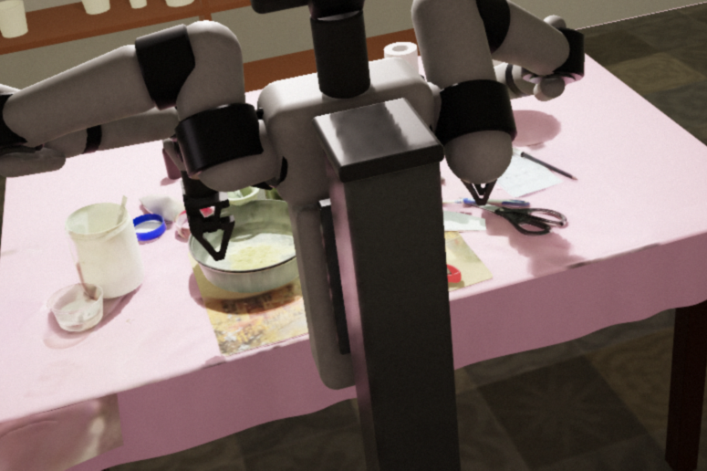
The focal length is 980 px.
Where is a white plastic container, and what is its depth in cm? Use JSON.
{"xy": [116, 239], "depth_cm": 167.7}
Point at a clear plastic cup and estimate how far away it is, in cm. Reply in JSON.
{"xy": [67, 308], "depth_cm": 169.0}
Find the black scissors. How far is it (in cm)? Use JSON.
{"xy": [515, 216], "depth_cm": 178.3}
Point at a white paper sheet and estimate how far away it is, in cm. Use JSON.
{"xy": [452, 217], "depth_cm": 180.5}
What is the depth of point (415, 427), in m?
1.150
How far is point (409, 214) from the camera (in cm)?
100.6
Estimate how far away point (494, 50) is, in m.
1.221
